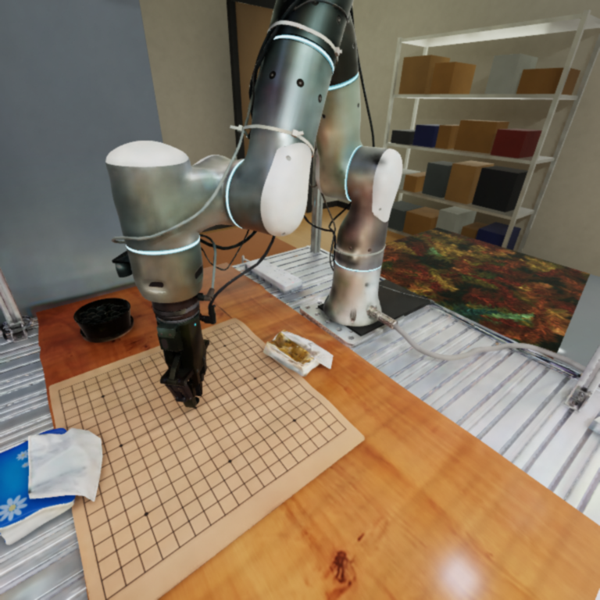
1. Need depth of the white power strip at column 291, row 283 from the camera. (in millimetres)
1070
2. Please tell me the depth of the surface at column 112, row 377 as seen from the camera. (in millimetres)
719
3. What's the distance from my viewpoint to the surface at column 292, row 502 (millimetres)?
512
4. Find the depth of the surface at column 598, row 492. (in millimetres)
538
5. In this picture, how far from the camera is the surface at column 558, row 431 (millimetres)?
638
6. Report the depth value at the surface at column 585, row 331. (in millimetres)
1104
